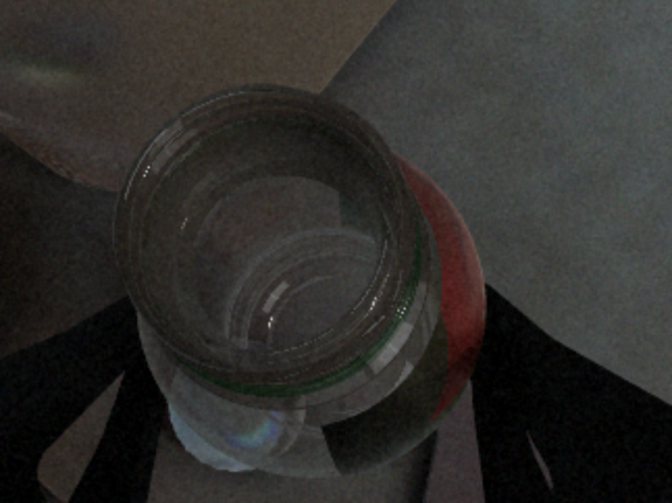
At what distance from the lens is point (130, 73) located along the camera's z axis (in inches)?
7.31

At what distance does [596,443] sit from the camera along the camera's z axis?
6.9 cm

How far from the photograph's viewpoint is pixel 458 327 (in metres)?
0.094

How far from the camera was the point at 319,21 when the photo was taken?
0.244 meters

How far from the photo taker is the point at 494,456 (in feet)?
0.383

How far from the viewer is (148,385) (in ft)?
0.418

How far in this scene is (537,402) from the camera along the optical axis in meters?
0.086
